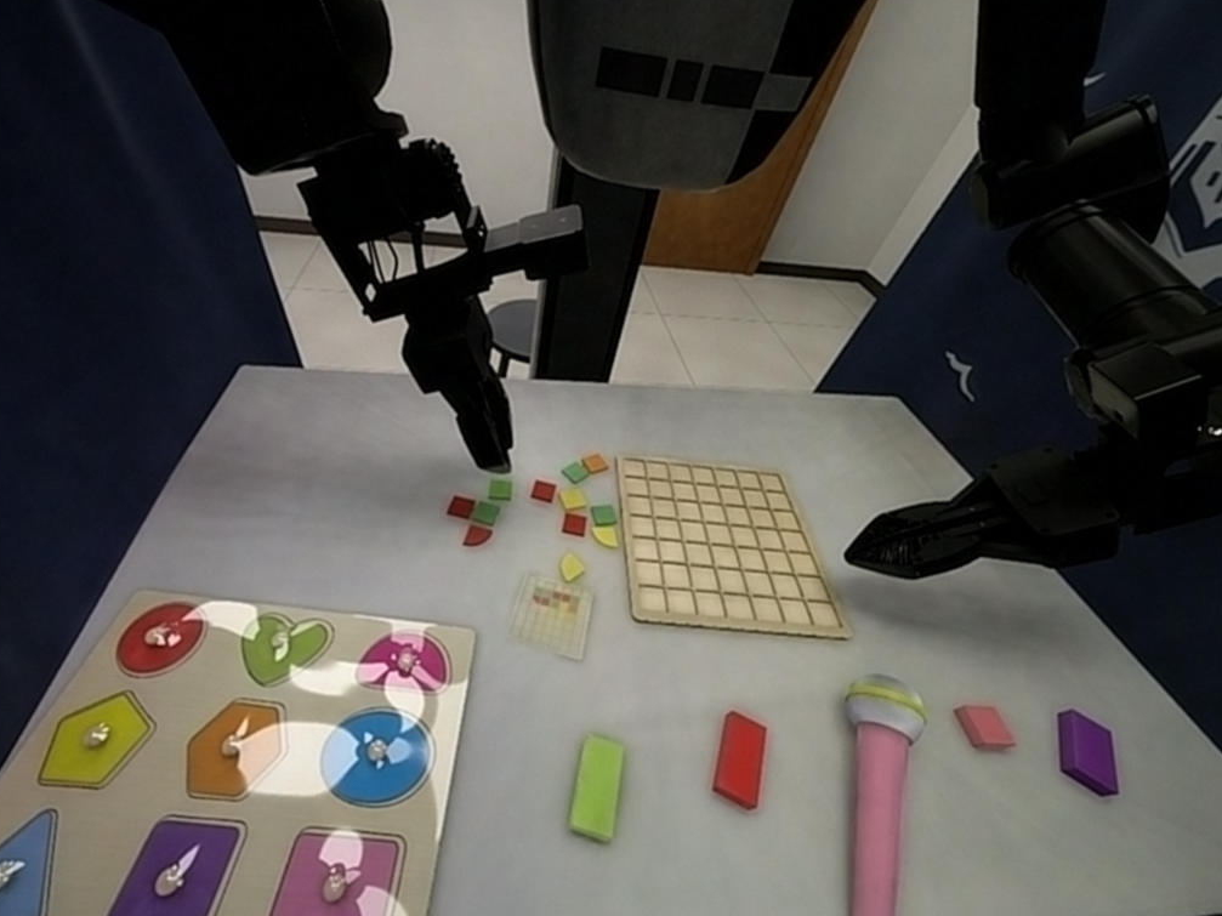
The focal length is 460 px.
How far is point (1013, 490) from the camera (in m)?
0.374
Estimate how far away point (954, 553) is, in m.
0.387
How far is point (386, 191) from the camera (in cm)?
26.9
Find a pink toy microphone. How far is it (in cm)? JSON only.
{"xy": [880, 838], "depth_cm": 31.9}
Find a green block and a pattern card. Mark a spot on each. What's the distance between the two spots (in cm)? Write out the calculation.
Green block: pixel (606, 764), depth ≈ 34.2 cm
Pattern card: pixel (546, 610), depth ≈ 43.3 cm
Offset across the image ≈ 9.6 cm
Depth offset = 43.3 − 34.2 = 9.1 cm
Straight-line distance = √(offset across the image² + depth offset²) = √(9.6² + 9.1²) = 13.2 cm
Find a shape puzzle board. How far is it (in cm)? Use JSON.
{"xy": [238, 752], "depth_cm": 32.1}
